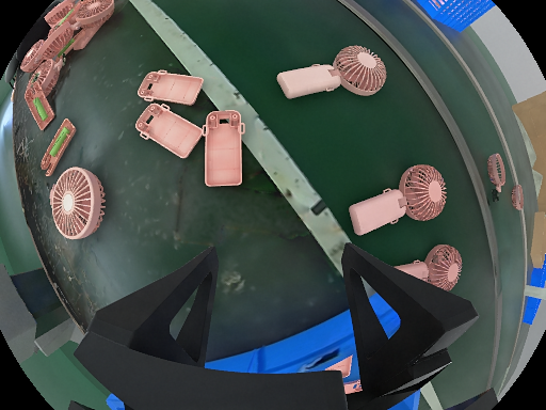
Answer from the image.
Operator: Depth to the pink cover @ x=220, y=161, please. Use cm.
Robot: 23.4 centimetres or so.
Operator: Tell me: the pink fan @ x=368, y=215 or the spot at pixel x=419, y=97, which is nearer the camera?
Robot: Closer: the pink fan @ x=368, y=215
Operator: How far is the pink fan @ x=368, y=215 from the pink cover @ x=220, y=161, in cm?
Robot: That's roughly 19.8 centimetres.
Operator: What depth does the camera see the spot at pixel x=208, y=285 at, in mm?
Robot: 99 millimetres.
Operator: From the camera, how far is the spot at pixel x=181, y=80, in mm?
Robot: It's about 229 millimetres away.
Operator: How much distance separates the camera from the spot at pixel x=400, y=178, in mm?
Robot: The depth is 287 millimetres.
